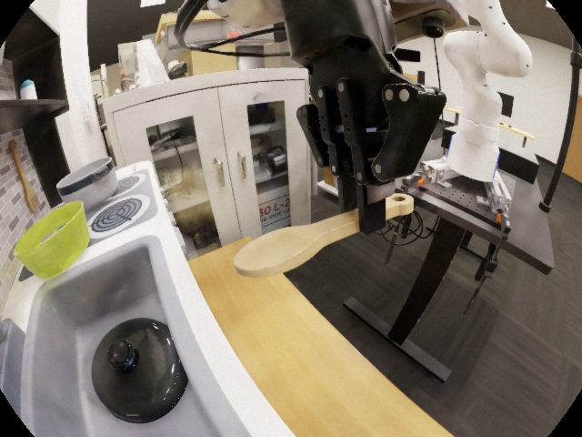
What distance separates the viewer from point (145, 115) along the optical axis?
2.214 ft

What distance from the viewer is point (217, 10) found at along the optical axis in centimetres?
11.5

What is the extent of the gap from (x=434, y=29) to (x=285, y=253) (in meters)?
0.20

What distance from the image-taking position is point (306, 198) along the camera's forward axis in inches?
53.06

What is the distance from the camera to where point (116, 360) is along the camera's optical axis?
0.14 meters

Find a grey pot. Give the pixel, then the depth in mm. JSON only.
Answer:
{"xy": [91, 191], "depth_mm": 282}

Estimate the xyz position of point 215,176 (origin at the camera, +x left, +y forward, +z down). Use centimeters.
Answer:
(32.5, 96.1, -18.3)

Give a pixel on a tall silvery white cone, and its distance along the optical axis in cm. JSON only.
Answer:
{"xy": [149, 75], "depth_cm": 63.4}

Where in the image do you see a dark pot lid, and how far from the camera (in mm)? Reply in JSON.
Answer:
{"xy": [147, 381], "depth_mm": 137}

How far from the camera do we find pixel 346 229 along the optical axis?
0.522 ft

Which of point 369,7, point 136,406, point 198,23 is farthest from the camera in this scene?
point 198,23

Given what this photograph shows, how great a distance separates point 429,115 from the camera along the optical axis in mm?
94

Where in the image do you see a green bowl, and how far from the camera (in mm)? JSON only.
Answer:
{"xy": [62, 258], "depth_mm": 160}

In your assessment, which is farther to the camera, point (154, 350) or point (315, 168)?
point (315, 168)

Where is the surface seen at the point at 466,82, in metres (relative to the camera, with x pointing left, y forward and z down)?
(-0.430, 0.385, -0.334)

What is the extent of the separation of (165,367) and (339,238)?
18.5 centimetres

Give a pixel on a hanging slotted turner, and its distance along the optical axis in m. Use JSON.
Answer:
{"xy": [29, 197], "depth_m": 0.233}

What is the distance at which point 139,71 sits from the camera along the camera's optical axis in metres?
0.60

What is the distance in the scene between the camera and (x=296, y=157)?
3.836 ft

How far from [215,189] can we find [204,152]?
0.18 m

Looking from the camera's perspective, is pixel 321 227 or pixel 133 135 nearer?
pixel 321 227

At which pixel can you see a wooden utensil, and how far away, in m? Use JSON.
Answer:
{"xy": [279, 249], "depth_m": 0.143}

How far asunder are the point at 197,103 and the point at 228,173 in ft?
1.11
